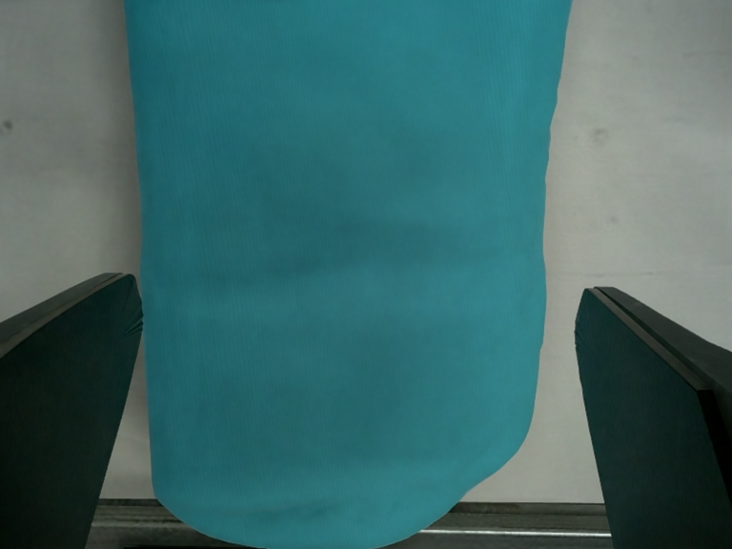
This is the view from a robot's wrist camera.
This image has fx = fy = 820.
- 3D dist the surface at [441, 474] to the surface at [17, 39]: 16.7cm.
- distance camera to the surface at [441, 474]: 23.0cm.
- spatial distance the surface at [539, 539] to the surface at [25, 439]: 23.8cm.
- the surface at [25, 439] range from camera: 10.6cm.
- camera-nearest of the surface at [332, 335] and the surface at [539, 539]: The surface at [332, 335].
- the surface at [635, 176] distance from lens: 24.1cm.
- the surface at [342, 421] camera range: 22.0cm.
